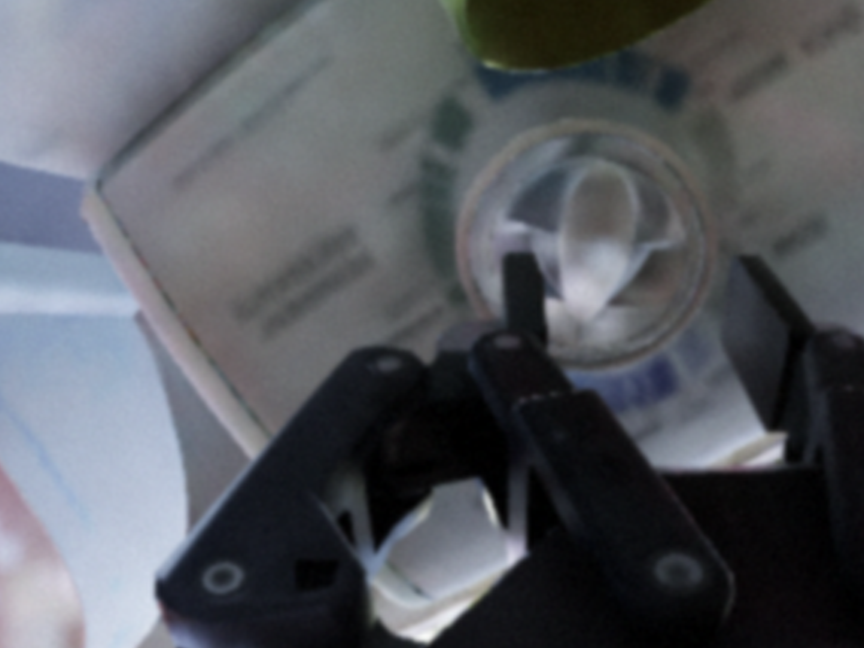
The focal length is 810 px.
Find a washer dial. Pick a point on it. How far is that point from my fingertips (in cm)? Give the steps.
Where the fingertips would meet: pixel (629, 292), depth ≈ 17.1 cm
Washer dial: pixel (646, 232), depth ≈ 18.7 cm
Ahead = object depth - fingertip depth = 18.7 - 17.1 = 1.6 cm
Right of the fingertips ≈ 0.8 cm
Down from the fingertips ≈ -1.7 cm
Distance = √(ahead² + right² + down²) = √(1.6² + 0.8² + (-1.7)²) = 2.5 cm
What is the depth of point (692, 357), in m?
0.22
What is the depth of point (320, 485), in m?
0.10
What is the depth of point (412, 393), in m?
0.12
